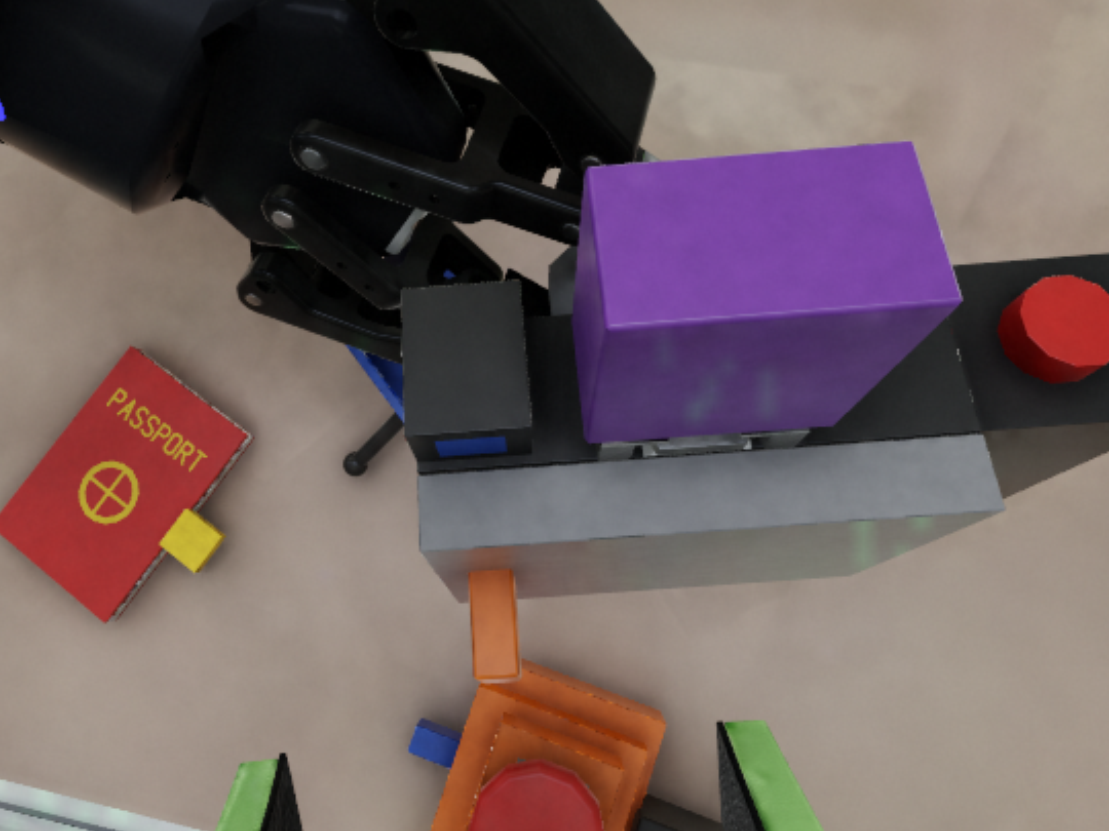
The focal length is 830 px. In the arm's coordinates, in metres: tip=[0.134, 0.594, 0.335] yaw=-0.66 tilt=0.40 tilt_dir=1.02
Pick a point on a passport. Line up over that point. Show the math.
Passport: pixel (81, 513)
Spot straight below the gripper: (543, 598)
Offset right in the picture ≈ -0.250 m
Offset up in the picture ≈ 0.067 m
Picture right, in the arm's axes = (cos(yaw), sin(yaw)) = (cos(-0.66), sin(-0.66)) = (0.790, -0.613)
Picture up, in the arm's axes = (-sin(yaw), cos(yaw)) = (0.613, 0.790)
Move = offset right * picture right + offset up * picture up = -0.250 * (0.790, -0.613) + 0.067 * (0.613, 0.790) = (-0.156, 0.206) m
New position = tip + move = (0.134, 0.594) + (-0.156, 0.206) = (-0.022, 0.800) m
Length of the move = sqrt((-0.156)^2 + 0.206^2) = 0.258 m
Already lined up (within 0.02 m)? 0.258 >= 0.02, so no
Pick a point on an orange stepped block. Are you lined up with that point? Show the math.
Orange stepped block: pixel (539, 749)
Spot straight below the gripper: (543, 598)
Offset right in the picture ≈ -0.006 m
Offset up in the picture ≈ -0.059 m
Picture right, in the arm's axes = (cos(yaw), sin(yaw)) = (cos(-0.66), sin(-0.66)) = (0.790, -0.613)
Picture up, in the arm's axes = (-sin(yaw), cos(yaw)) = (0.613, 0.790)
Move = offset right * picture right + offset up * picture up = -0.006 * (0.790, -0.613) + (-0.059) * (0.613, 0.790) = (-0.041, -0.043) m
New position = tip + move = (0.134, 0.594) + (-0.041, -0.043) = (0.093, 0.551) m
Length of the move = sqrt((-0.041)^2 + (-0.043)^2) = 0.059 m
Lined up (within 0.02 m)? 0.059 >= 0.02, so no
